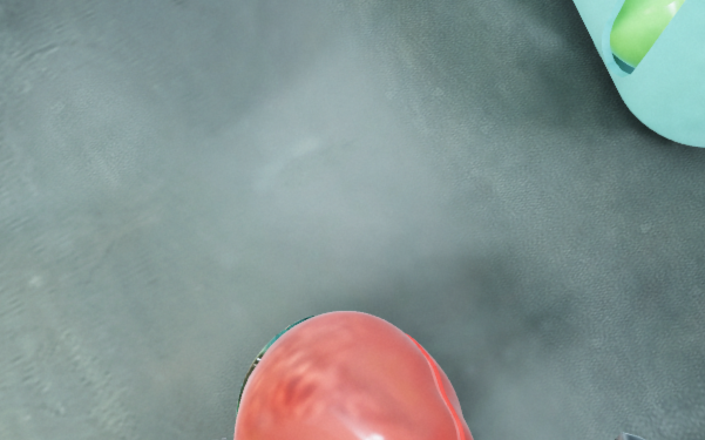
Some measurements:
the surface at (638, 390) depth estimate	5.7 inches
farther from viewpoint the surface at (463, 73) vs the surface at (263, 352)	The surface at (463, 73)
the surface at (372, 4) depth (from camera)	6.6 inches
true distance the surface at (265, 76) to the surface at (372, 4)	1.4 inches
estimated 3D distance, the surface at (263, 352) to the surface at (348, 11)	3.9 inches
